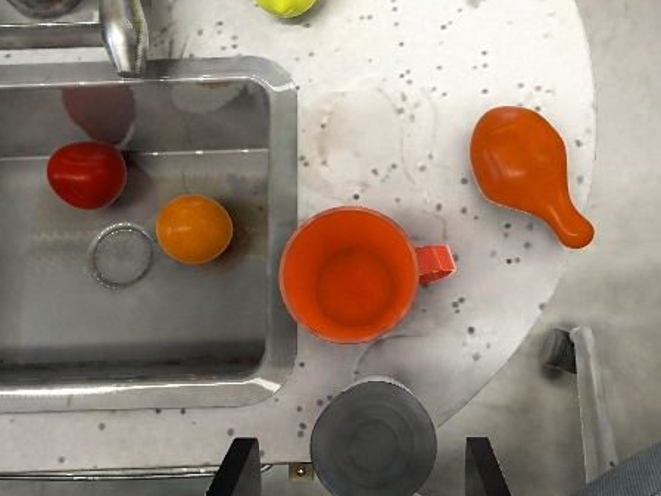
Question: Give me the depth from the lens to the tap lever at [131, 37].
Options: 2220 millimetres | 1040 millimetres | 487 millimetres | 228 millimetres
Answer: 228 millimetres

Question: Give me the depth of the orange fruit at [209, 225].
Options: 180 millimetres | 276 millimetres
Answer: 276 millimetres

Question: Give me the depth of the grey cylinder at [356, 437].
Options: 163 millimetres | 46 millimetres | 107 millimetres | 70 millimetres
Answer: 163 millimetres

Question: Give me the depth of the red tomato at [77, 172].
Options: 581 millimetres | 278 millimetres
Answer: 278 millimetres

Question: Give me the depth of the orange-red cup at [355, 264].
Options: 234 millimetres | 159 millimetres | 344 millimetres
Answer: 234 millimetres

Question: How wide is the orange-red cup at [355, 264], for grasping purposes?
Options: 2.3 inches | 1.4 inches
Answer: 2.3 inches

